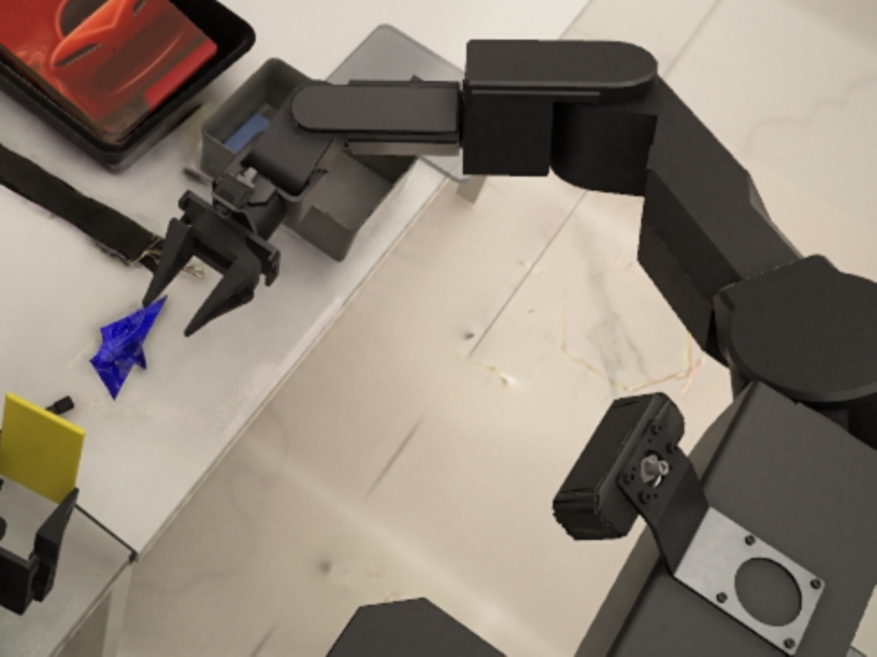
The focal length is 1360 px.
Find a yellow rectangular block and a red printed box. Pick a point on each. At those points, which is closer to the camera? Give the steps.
Yellow rectangular block: pixel (26, 454), depth ≈ 108.9 cm
Red printed box: pixel (36, 4), depth ≈ 147.8 cm
Depths: 108.9 < 147.8
Closer: yellow rectangular block
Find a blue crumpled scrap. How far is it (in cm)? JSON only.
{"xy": [110, 355], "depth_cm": 131.6}
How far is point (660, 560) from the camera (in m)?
0.771
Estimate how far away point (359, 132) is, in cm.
120.5
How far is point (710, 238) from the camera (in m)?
0.999
